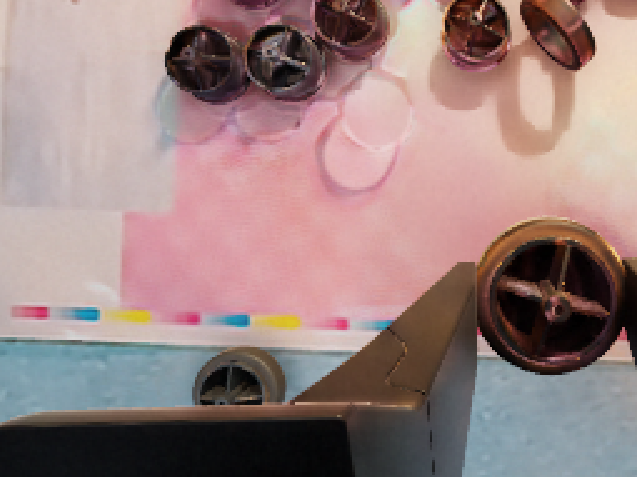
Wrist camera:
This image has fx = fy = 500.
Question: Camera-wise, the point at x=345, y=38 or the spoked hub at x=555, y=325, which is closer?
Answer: Going with the spoked hub at x=555, y=325.

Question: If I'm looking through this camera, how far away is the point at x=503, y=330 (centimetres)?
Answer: That's 9.4 cm.

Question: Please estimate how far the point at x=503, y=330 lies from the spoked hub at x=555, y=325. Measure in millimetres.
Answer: ~17 mm

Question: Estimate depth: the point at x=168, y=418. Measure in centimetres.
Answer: It's roughly 4.1 cm from the lens.

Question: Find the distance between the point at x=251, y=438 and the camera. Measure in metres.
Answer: I'd say 0.039 m.

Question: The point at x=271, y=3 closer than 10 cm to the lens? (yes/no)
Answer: no

